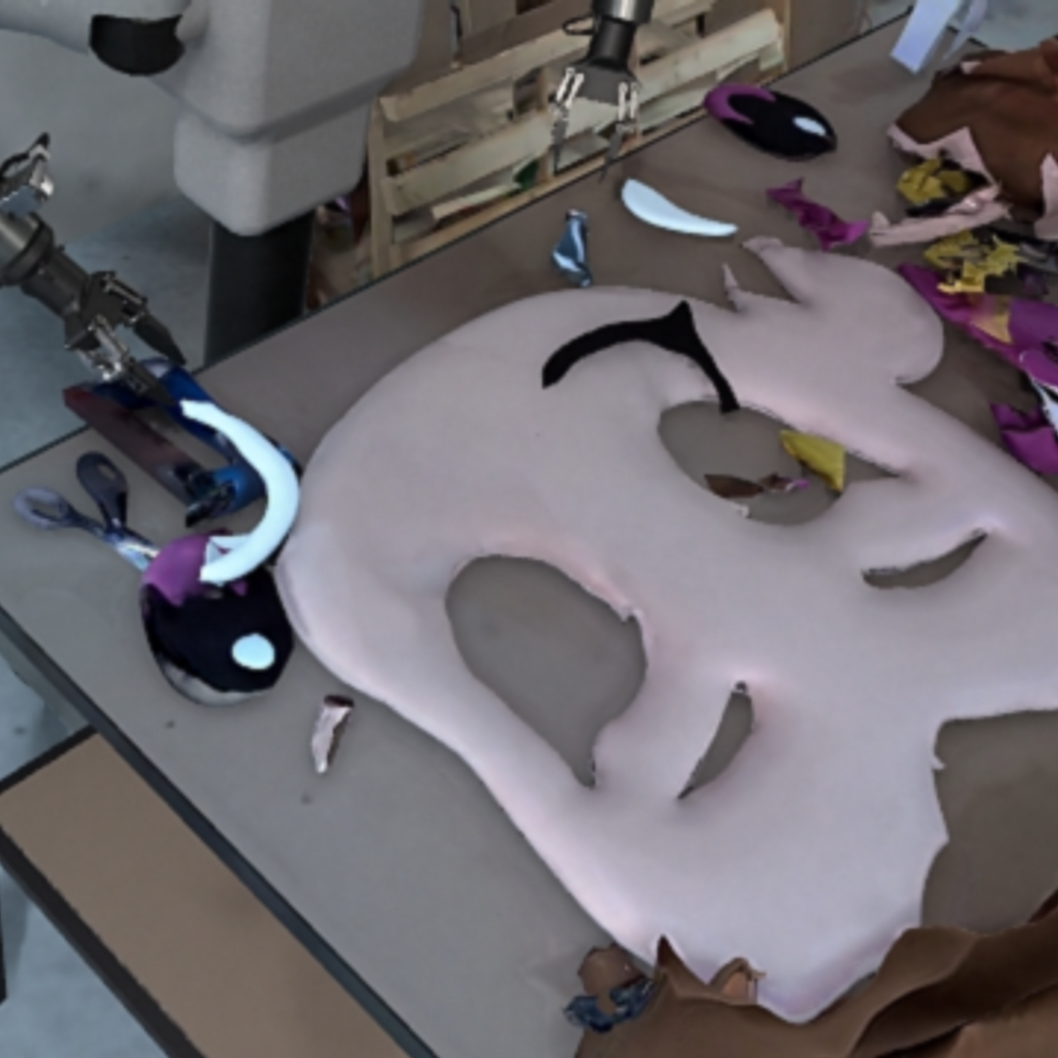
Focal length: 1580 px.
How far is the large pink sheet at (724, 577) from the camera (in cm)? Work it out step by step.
Physical size ≈ 70.2 cm
Endpoints: (460, 327), (934, 776)
Size in the image = √((934 - 460)² + (776 - 327)²) = 653 px
Depth = focal length · physical size / size in the image = 1580 · 70.2 / 653 = 169.9 cm
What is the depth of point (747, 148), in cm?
217.0
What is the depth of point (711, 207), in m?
2.06
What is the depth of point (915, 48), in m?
2.36
